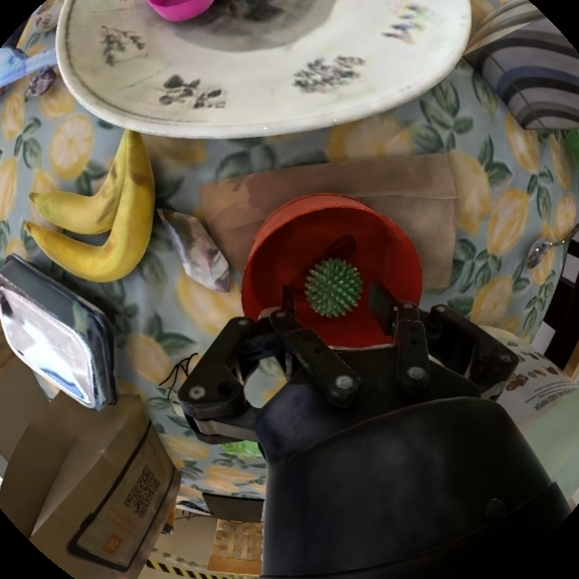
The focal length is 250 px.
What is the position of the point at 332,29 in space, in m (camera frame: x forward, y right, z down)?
(0.124, 0.035, -0.208)

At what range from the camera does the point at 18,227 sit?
7.36 inches

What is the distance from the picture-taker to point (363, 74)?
0.408ft

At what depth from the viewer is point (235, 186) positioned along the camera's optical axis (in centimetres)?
18.8

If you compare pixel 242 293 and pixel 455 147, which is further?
pixel 455 147

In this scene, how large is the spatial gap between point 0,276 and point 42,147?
0.505ft

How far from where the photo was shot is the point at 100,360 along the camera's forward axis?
19.5cm

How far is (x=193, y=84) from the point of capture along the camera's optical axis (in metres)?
0.132

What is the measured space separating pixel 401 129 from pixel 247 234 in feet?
0.534

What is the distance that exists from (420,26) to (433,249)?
198 mm

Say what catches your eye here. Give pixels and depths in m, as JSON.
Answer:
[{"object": "bananas", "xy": [88, 216], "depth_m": 0.161}]

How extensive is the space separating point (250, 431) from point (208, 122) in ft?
0.506

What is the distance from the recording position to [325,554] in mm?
24

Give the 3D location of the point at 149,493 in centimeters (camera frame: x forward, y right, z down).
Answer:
(27.2, -22.4, 33.3)

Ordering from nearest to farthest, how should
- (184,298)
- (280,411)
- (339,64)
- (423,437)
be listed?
(423,437) → (280,411) → (339,64) → (184,298)

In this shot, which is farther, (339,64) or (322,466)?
(339,64)

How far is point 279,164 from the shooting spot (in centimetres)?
18.5

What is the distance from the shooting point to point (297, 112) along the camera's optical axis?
122 mm
